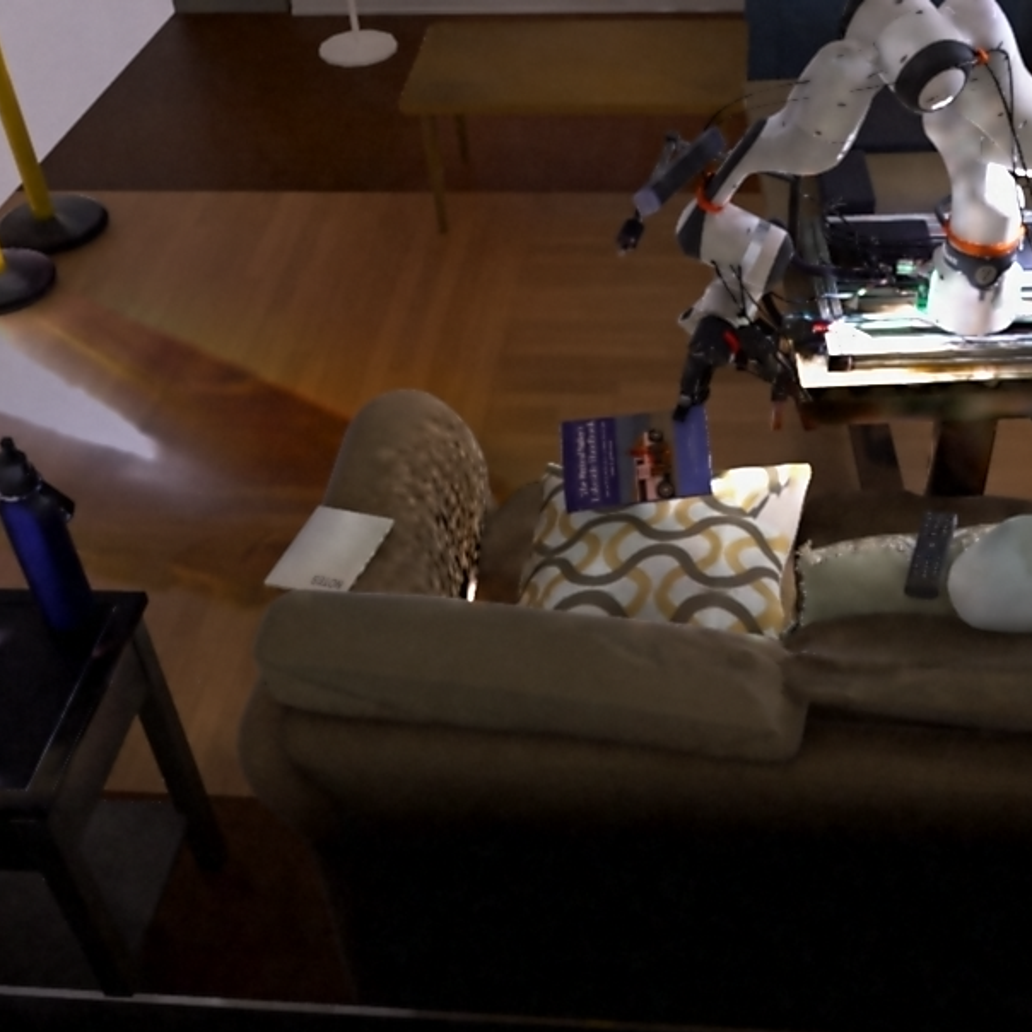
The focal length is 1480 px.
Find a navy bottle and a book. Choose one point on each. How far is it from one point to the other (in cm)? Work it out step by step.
Navy bottle: at (43, 576), depth ≈ 217.3 cm
Book: at (667, 448), depth ≈ 233.0 cm
Gap across the image ≈ 94.8 cm
Depth gap = 233.0 - 217.3 = 15.7 cm
Total distance = √(gap across the image² + depth gap²) = √(94.8² + 15.7²) = 96.1 cm
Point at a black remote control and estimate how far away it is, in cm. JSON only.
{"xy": [928, 547], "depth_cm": 201.8}
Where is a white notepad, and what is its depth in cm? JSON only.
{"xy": [335, 539], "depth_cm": 227.0}
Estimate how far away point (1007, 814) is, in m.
1.88
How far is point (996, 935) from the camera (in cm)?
206.1
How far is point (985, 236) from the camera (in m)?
2.39
